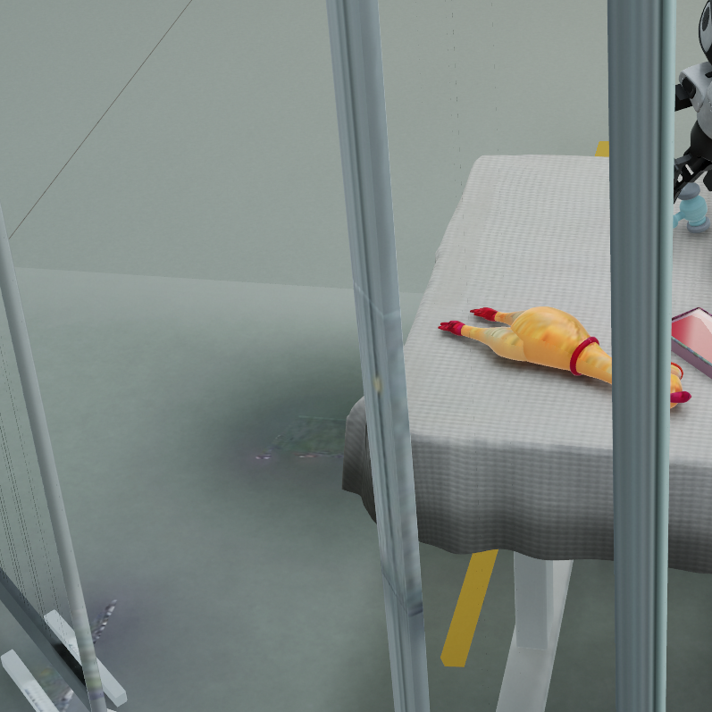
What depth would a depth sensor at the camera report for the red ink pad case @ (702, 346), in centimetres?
221
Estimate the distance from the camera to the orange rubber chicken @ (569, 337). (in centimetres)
219
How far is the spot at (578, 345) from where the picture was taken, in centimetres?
219
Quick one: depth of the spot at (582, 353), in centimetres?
218
